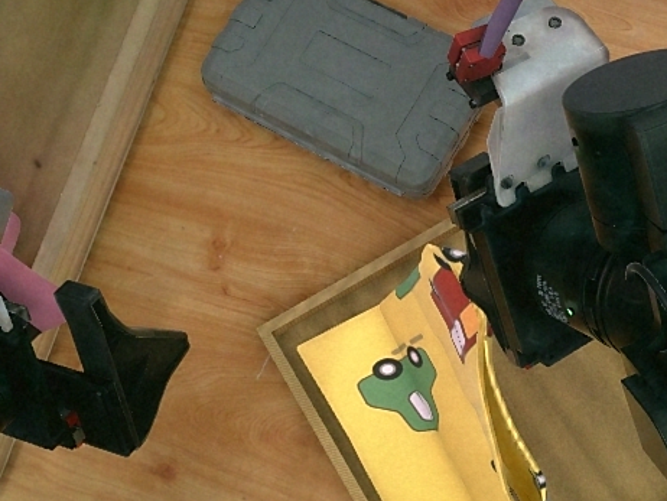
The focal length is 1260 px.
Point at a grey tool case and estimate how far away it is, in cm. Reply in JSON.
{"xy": [393, 94], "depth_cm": 92.4}
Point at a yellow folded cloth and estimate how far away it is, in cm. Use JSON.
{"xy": [459, 442], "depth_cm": 83.6}
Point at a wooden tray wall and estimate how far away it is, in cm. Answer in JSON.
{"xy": [422, 241], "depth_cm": 91.4}
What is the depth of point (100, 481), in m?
0.907
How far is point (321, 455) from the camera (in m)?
0.900
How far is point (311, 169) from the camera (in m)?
0.964
